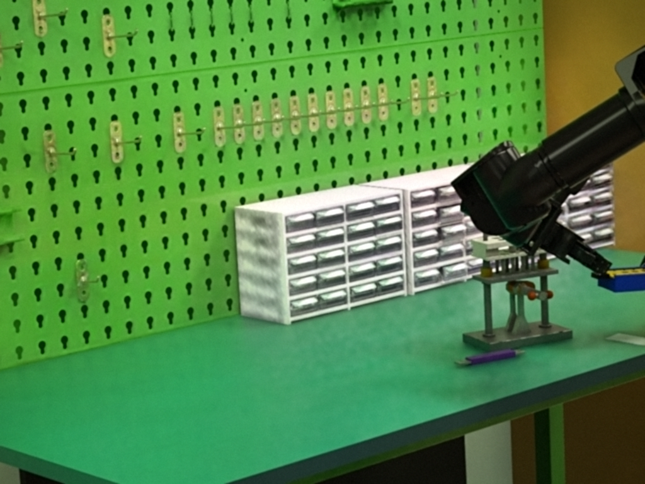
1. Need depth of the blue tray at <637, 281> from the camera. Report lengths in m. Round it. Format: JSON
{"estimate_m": 3.3}
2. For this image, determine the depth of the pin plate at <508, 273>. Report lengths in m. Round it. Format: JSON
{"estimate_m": 3.4}
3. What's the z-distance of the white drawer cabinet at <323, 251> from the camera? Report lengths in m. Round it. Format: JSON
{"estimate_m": 3.7}
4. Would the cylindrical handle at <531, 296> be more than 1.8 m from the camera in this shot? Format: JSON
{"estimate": true}
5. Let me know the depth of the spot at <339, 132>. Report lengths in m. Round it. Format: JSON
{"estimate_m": 3.9}
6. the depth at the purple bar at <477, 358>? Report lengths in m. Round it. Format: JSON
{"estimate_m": 3.3}
